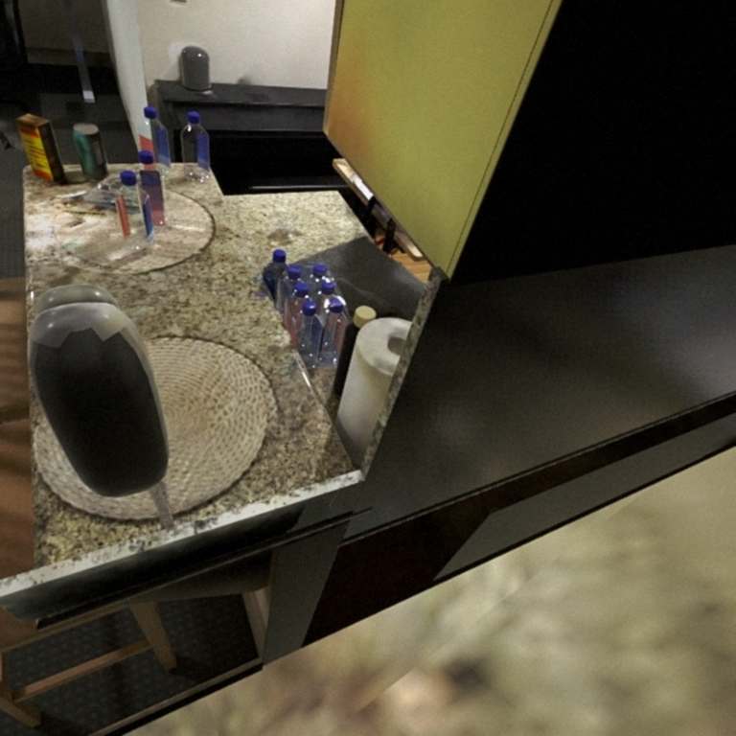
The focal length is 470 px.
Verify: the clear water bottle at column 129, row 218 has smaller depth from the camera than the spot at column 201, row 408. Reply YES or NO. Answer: NO
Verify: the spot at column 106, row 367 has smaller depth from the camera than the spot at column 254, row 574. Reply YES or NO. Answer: YES
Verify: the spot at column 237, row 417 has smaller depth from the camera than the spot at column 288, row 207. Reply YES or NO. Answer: YES
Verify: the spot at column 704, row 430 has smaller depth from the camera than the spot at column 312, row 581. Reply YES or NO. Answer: NO
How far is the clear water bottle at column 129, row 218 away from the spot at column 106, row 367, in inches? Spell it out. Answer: thirty-four inches
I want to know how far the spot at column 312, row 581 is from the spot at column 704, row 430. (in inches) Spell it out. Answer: sixty inches
